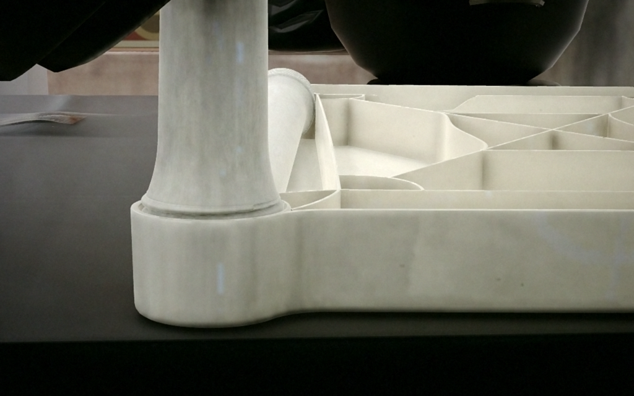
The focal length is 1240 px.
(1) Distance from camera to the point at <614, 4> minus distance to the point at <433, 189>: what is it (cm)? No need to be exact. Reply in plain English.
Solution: 127 cm more distance.
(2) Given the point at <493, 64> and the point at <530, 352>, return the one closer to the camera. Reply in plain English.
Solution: The point at <530, 352> is in front.
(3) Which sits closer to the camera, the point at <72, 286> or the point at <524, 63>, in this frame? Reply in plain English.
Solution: I'd say the point at <72, 286>.
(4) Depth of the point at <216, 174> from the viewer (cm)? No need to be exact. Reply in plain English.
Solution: The depth is 44 cm.
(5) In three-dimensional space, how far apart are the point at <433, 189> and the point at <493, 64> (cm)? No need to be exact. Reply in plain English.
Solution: It's about 120 cm.
